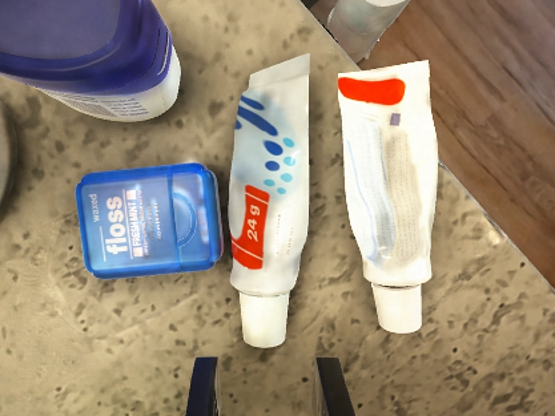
What horizontal-and-vertical displacement aligns the gripper with the small toothpaste tube at x=264, y=246? [centimetres] No need to be exact. Say it as you would aloud.
Answer:
Left zero centimetres and up three centimetres
What vertical jog, in the end effector's frame, puts the fingertips in line with the small white tube at x=391, y=99? [centimetres] No need to be exact. Say it as you would aloud.
Answer:
Up eight centimetres
how far to the blue floss box at x=152, y=217 from gripper tips in each direction
[centimetres] No need to be exact. Say it as you would aloud.
Answer:
Left four centimetres, up four centimetres and forward three centimetres
By how much should the gripper move forward to bring its tips level with the spot at x=461, y=307? [centimetres] No need to be exact. Say it as you would aloud.
Answer:
Three centimetres
Give the depth of the small toothpaste tube at x=264, y=246 relative to the camera. [centimetres] No need to be exact. Say it as you would aloud.
Answer:
Twelve centimetres
